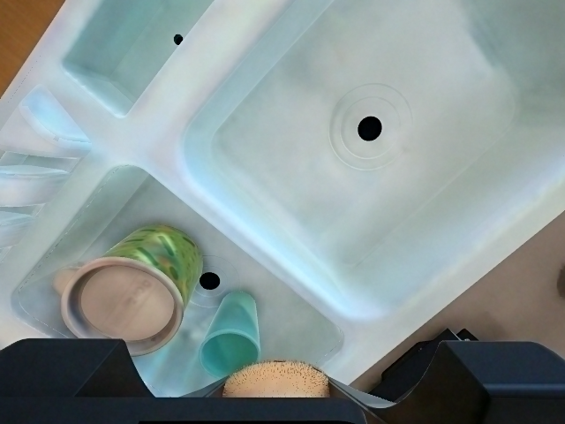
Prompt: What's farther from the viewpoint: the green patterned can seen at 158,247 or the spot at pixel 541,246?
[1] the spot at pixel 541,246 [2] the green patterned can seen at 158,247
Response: [1] the spot at pixel 541,246

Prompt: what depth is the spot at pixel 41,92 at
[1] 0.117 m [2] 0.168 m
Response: [1] 0.117 m

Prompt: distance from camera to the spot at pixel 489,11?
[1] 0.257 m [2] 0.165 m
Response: [2] 0.165 m

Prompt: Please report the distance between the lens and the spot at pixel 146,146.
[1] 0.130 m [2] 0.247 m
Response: [1] 0.130 m

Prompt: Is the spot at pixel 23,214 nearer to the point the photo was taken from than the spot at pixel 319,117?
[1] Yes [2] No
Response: [1] Yes

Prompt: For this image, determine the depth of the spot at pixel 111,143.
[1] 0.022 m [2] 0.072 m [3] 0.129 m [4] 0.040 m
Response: [3] 0.129 m

